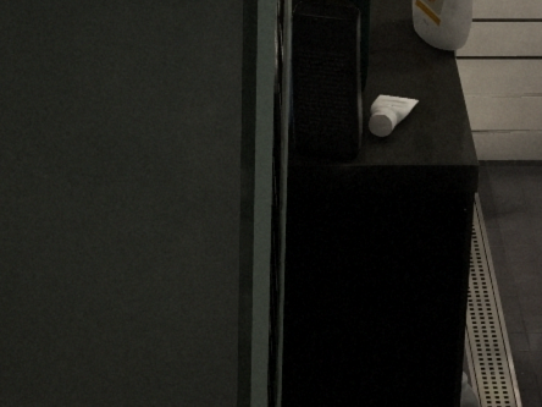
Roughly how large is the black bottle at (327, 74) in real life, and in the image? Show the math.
Real span ≈ 14.8 cm
Edges: (327, 3), (327, 140)
Span in the image = 140 - 3 = 137 px
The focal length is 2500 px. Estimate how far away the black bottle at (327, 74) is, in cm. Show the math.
Distance = focal length * real span / span in the image = 2500 * 14.8 / 137 = 270.1 cm
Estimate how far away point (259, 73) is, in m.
2.554
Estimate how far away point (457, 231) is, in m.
2.699
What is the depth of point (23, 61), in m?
3.090
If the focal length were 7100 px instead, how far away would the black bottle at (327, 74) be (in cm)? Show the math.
Distance = focal length * real span / span in the image = 7100 * 14.8 / 137 = 767.0 cm
